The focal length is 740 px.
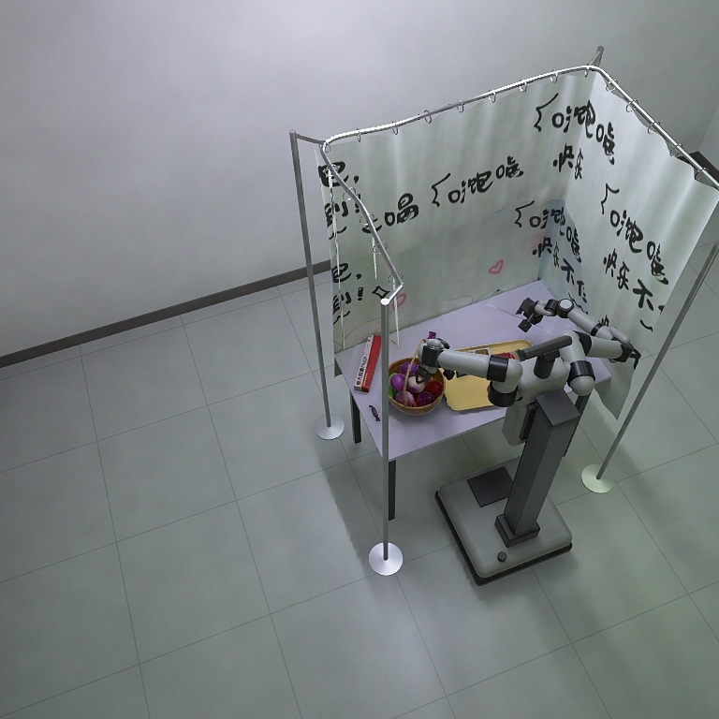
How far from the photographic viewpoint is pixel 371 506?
3637mm

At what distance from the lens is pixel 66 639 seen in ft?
10.839

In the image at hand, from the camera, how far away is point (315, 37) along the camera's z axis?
131.54 inches

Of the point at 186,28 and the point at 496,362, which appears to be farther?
the point at 186,28

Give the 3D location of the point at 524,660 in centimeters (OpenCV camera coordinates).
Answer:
(71.6, 130.5, 319.4)

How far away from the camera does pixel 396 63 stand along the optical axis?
359.9cm

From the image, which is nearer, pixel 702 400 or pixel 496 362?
pixel 496 362

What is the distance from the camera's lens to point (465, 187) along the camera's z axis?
9.163 ft

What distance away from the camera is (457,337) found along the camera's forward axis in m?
3.302

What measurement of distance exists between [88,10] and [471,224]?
5.684ft

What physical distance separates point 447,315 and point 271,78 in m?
1.370

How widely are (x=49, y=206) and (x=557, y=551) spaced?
113.35 inches

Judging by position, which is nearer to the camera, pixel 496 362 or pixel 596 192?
pixel 496 362

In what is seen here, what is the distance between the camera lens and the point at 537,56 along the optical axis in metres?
3.879

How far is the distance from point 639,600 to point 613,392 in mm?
970

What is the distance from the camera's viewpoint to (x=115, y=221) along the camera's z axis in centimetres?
372.1

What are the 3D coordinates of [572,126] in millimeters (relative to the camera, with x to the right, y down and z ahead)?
(795, -868, 2750)
